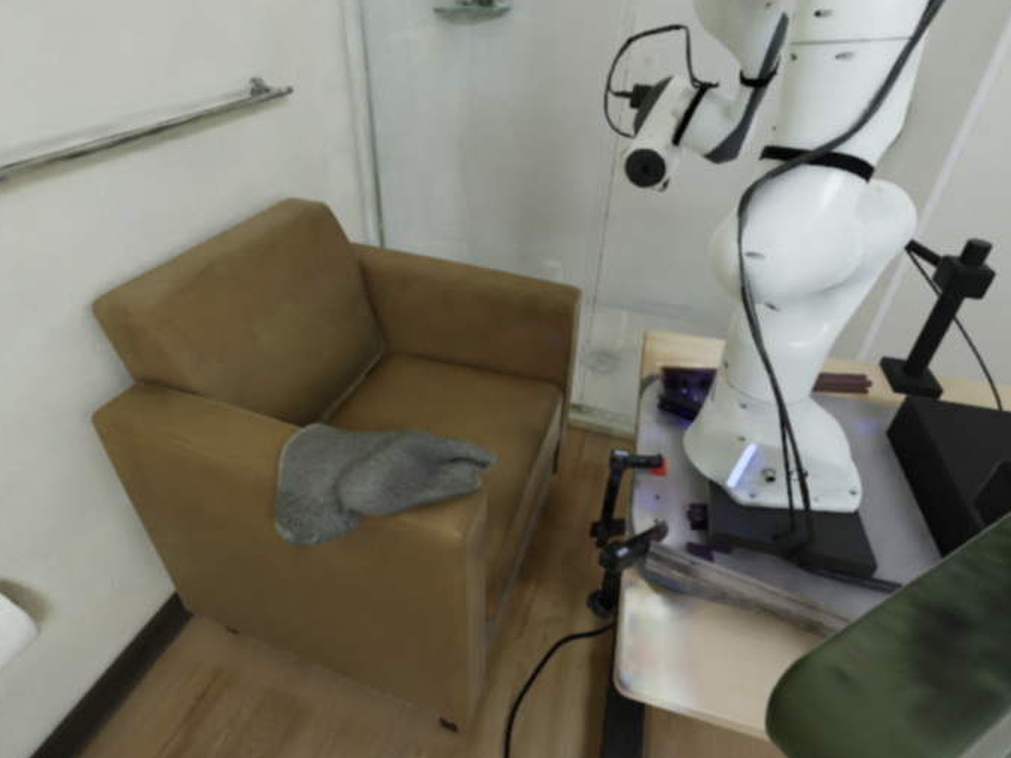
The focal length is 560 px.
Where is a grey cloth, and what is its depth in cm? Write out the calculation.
Location: (411, 465)
Edge pixels: (278, 483), (469, 492)
Span in the image = sqrt((469 - 278)^2 + (492 - 483)^2) = 191 px
Actual span: about 28.4 cm
Depth = focal length * actual span / span in the image = 560 * 28.4 / 191 = 83.3 cm
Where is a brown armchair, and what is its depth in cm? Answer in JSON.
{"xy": [372, 340], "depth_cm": 150.5}
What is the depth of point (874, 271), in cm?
60.1
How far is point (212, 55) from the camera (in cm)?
113.3
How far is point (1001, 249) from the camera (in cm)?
130.0
